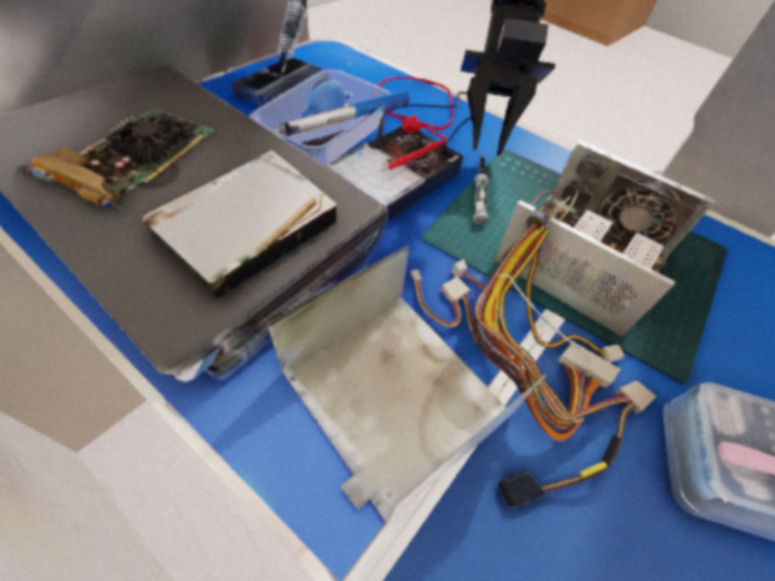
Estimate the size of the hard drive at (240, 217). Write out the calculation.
True size ≈ 14.0 cm
Endpoints: (175, 260), (304, 177)
Size in pixels = √((304 − 175)² + (260 − 177)²) = 153 px
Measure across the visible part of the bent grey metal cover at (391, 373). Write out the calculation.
True size ≈ 15.7 cm
Endpoints: (321, 293), (464, 456)
Size in pixels = √((464 − 321)² + (456 − 293)²) = 217 px
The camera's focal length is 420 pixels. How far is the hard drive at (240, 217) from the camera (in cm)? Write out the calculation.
Depth = focal length × true size / size in pixels = 420 × 14.0 / 153 = 38.4 cm
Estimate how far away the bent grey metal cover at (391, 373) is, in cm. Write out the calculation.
Depth = focal length × true size / size in pixels = 420 × 15.7 / 217 = 30.4 cm
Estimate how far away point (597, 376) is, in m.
0.368
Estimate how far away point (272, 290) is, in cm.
35.4
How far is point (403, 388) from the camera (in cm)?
35.9
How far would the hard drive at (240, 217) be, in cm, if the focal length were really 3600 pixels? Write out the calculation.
Depth = focal length × true size / size in pixels = 3600 × 14.0 / 153 = 329.4 cm
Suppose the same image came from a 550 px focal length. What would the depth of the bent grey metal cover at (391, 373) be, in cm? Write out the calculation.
Depth = focal length × true size / size in pixels = 550 × 15.7 / 217 = 39.8 cm
